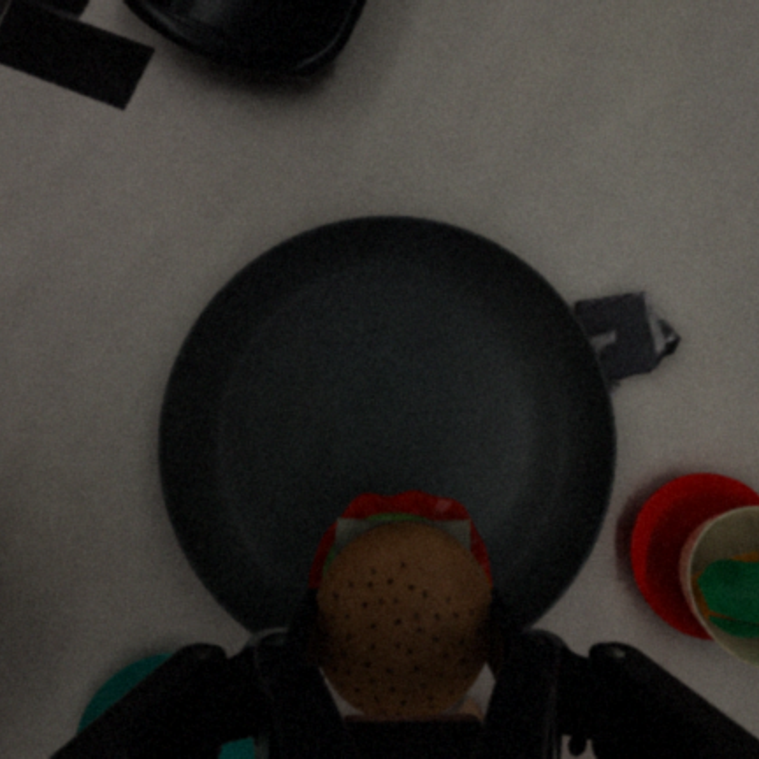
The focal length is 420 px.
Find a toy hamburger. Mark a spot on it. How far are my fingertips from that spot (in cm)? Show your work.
Where the fingertips would meet: at (402, 610), depth: about 16.6 cm
Toy hamburger: at (394, 612), depth: about 13.6 cm
Ahead = object depth - fingertip depth = 13.6 - 16.6 = -3.0 cm
Right of the fingertips: about -0.3 cm
Down from the fingertips: about -1.6 cm
Distance = sqrt(ahead^2 + right^2 + down^2) = sqrt((-3.0)^2 + (-0.3)^2 + (-1.6)^2) = 3.4 cm
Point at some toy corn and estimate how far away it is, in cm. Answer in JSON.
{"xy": [742, 587], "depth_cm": 21.6}
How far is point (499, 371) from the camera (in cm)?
26.4
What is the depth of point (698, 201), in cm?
28.7
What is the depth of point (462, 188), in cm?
28.4
